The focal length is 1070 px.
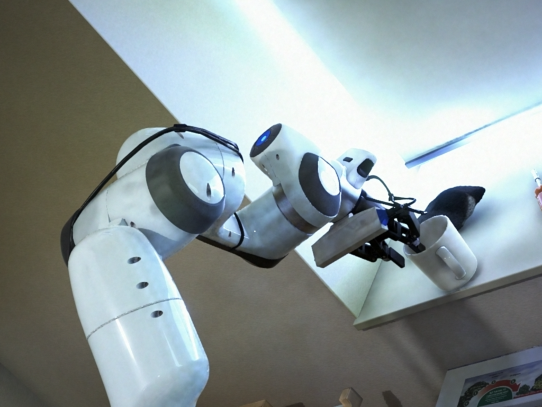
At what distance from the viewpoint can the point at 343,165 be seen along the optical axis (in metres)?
1.68

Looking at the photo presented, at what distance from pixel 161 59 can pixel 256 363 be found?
67.2 cm

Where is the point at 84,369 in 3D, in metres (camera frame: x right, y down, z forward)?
(-0.413, 0.368, 2.363)

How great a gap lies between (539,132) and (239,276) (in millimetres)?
619

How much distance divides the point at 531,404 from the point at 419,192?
1.834ft

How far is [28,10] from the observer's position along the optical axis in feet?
5.63

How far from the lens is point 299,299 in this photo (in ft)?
6.37

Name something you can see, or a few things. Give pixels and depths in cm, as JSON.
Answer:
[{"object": "white mug", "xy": [440, 267], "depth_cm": 173.0}]

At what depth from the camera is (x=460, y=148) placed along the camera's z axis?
215.8 cm

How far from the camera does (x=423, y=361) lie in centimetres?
193.0

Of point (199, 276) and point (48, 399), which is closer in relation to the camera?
point (199, 276)

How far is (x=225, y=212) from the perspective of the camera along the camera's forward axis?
54.84 inches

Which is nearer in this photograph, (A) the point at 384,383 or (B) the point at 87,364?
(A) the point at 384,383

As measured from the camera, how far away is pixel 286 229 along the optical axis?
1556 mm

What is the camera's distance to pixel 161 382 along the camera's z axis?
107.7 cm

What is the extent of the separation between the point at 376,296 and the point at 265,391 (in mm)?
377

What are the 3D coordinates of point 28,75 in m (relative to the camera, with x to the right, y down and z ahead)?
(-0.413, -0.218, 1.814)

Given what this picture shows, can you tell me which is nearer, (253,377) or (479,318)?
(479,318)
